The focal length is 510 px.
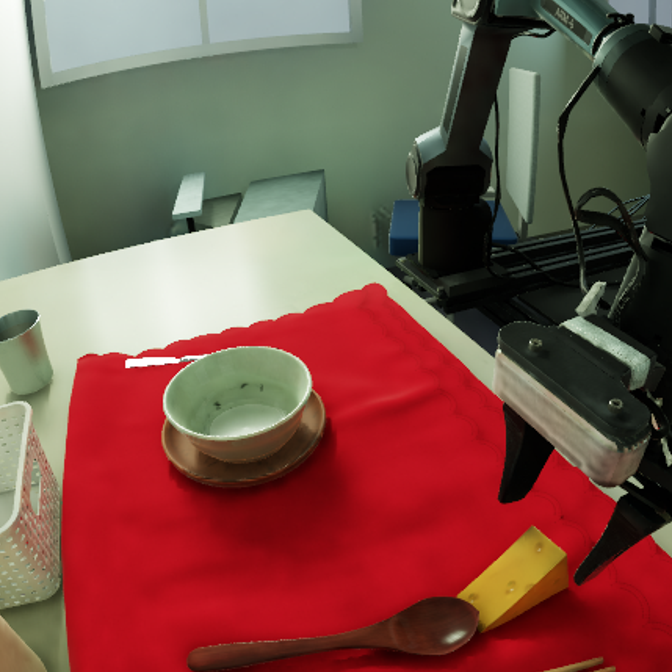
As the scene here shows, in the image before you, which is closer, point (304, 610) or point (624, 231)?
point (624, 231)

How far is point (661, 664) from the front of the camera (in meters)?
0.23

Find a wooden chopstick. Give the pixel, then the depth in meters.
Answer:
[583,664], 0.239 meters

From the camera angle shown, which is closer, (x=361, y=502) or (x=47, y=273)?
(x=361, y=502)

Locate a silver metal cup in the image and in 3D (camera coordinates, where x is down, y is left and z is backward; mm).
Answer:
(13,329), at (-4, 395, -546)

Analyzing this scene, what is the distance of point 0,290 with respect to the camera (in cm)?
80.7

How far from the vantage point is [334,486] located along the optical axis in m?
0.39

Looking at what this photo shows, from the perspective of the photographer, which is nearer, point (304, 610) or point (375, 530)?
point (304, 610)

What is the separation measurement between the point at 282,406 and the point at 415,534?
0.18 m

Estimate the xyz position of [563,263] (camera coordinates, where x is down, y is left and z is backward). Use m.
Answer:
(-0.104, -0.330, -0.694)

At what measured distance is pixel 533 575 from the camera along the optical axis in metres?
0.27

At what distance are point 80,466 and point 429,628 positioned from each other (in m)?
0.32

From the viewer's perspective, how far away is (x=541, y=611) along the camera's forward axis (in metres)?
0.28

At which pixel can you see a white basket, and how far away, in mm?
[13, 572], 279 mm

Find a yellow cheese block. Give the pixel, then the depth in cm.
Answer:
[528, 580], 27.2 cm

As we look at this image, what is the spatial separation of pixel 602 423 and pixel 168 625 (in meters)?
0.29

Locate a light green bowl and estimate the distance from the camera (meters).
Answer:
[263, 398], 0.479 meters

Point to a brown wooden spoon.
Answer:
(445, 632)

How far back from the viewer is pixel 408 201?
6.637 feet

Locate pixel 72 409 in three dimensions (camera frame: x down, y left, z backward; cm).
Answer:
(7.7, 26.9, -47.7)

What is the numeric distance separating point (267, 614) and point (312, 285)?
489mm

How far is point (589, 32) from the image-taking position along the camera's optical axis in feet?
0.81

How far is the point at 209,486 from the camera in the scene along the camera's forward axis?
40.0 cm
